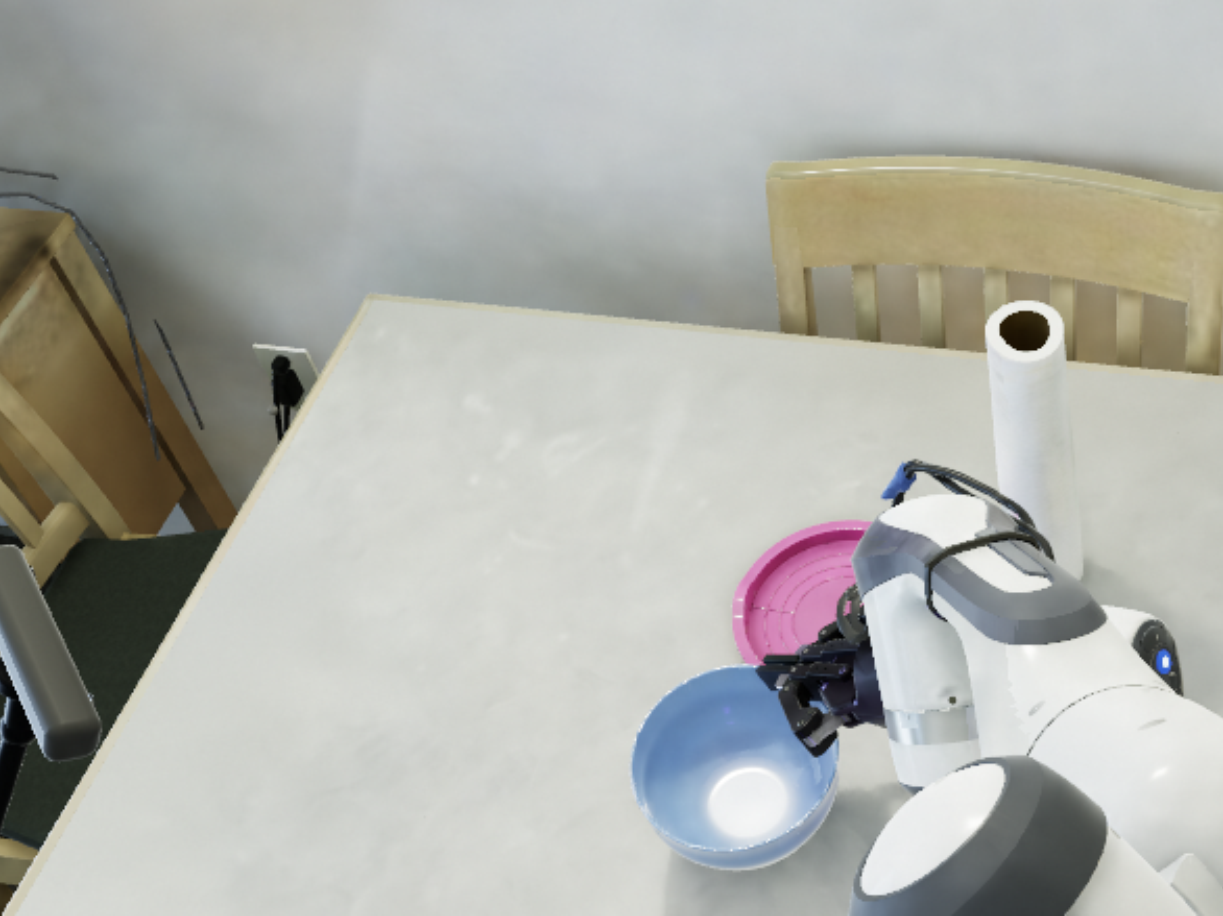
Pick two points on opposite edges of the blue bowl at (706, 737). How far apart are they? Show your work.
Physical size ≈ 15.2 cm
Opposite edges: (653, 705), (807, 838)
Apparent size = √((807 − 653)² + (838 − 705)²) = 203 px
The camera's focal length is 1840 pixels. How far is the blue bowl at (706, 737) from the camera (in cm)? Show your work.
Depth = focal length × physical size / apparent size = 1840 × 15.2 / 203 = 137.8 cm
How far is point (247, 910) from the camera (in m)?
1.388
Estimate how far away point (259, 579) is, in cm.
161.8
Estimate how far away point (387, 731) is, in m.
1.482
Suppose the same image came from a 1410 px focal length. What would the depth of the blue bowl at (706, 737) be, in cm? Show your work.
Depth = focal length × physical size / apparent size = 1410 × 15.2 / 203 = 105.6 cm
